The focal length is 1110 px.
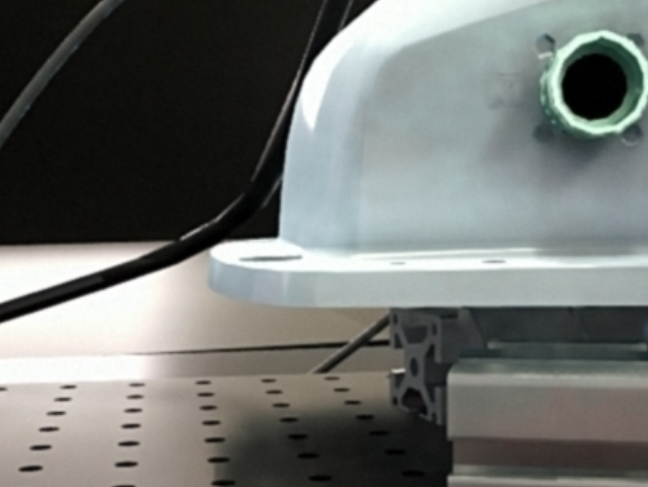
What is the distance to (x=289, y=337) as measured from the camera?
760 millimetres

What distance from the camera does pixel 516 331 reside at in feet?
1.19

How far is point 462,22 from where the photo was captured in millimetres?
263

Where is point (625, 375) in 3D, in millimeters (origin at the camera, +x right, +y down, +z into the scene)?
(66, 29, 240)

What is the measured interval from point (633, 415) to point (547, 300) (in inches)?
1.24

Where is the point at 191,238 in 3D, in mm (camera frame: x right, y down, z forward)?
(-48, -1, 408)

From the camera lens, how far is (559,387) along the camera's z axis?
9.49 inches

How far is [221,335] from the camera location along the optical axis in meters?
0.77

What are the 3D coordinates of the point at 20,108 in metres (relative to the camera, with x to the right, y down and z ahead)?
(-0.113, -0.050, 0.432)

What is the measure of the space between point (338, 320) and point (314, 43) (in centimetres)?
53.2

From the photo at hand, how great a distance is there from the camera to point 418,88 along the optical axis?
264mm

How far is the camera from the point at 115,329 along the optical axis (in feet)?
2.68

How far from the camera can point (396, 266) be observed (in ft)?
0.81

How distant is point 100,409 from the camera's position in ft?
1.29
